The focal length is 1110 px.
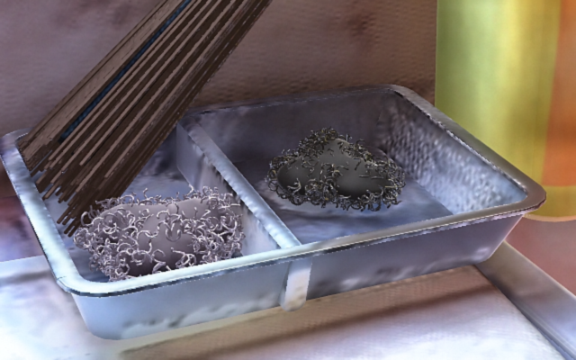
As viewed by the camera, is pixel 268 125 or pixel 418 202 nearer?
pixel 418 202

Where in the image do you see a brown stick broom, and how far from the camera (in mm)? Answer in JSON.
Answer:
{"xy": [130, 117], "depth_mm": 480}

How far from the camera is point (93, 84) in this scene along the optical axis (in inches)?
19.27

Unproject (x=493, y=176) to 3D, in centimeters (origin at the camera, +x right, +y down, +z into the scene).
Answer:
(9.3, -0.1, 50.2)

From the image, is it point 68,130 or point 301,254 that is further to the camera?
point 68,130

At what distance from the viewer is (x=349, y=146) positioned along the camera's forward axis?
0.55 meters

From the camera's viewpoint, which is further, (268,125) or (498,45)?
(268,125)

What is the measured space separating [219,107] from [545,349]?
214 millimetres

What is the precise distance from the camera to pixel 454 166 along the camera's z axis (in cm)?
52.9

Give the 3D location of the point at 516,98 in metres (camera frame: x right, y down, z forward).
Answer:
(0.106, -0.038, 0.517)

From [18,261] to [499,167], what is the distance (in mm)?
217

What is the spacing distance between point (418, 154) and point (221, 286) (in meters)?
0.17

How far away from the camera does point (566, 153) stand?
51.8cm

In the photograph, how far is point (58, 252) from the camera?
42.5cm

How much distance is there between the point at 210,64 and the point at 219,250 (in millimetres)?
89

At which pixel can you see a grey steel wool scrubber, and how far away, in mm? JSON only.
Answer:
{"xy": [166, 224], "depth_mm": 438}

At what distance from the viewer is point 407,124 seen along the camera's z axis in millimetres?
570

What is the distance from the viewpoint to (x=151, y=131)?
490 millimetres

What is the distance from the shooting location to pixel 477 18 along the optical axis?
1.748 feet
